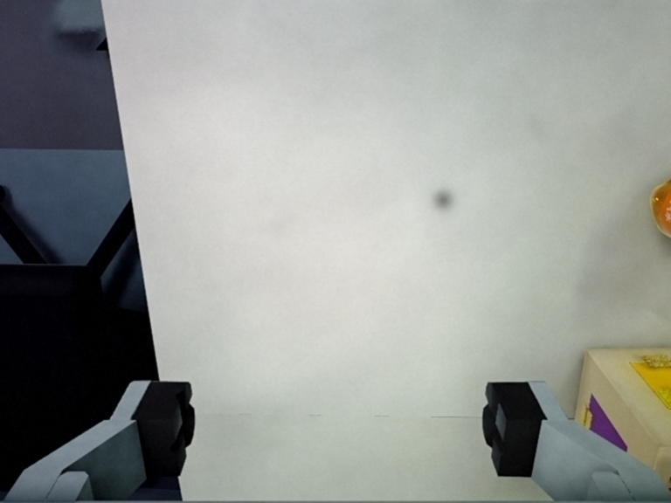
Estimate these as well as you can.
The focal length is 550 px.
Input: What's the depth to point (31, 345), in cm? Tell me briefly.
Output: Relative to the camera, point (31, 345) sits at a depth of 90.9 cm.
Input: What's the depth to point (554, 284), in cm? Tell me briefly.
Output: In camera coordinates, point (554, 284) has a depth of 49.7 cm.
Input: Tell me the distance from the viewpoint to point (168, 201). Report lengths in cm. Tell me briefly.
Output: The estimated depth of point (168, 201) from the camera is 47.5 cm.
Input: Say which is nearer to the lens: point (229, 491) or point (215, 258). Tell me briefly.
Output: Of point (229, 491) and point (215, 258), the shallower in depth is point (215, 258).
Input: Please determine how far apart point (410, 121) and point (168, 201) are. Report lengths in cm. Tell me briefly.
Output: Between point (410, 121) and point (168, 201), the distance is 21.5 cm.
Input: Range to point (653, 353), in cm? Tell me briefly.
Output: Point (653, 353) is at a depth of 51.0 cm.
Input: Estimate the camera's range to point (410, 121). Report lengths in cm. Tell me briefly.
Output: Point (410, 121) lies at roughly 44.6 cm from the camera.
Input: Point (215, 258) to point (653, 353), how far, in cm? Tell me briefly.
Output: The distance from point (215, 258) to point (653, 353) is 41.0 cm.
